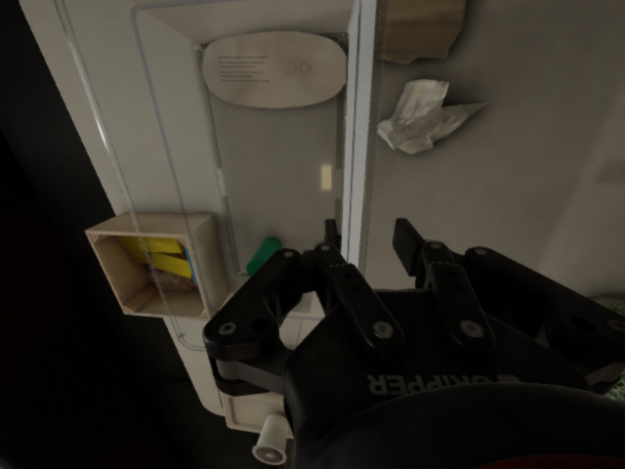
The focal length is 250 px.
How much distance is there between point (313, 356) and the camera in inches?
2.83

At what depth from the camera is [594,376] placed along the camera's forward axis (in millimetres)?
74

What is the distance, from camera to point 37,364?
2.356 ft

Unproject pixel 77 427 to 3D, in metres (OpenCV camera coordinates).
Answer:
(-0.790, 0.649, 0.833)

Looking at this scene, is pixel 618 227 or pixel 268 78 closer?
pixel 268 78

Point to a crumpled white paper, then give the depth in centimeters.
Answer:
(430,122), 22.9 centimeters

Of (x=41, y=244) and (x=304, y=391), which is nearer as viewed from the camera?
(x=304, y=391)

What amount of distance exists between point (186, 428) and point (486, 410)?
157.1cm

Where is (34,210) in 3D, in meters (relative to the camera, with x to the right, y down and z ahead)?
(-0.757, -0.065, 0.675)

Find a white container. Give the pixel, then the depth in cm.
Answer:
[275,440], 35.5 cm

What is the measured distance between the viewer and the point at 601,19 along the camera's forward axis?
20.4 cm

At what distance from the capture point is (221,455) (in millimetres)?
1249

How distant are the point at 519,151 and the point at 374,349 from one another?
293 mm

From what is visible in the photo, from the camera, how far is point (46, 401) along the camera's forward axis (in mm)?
747

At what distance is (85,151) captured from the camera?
1.968 feet

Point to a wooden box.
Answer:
[132,288]

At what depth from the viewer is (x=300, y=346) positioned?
0.076 m

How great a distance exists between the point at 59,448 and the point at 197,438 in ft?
1.858

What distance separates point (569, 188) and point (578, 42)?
0.438 ft

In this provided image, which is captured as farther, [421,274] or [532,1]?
[532,1]

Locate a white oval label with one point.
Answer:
(254, 80)
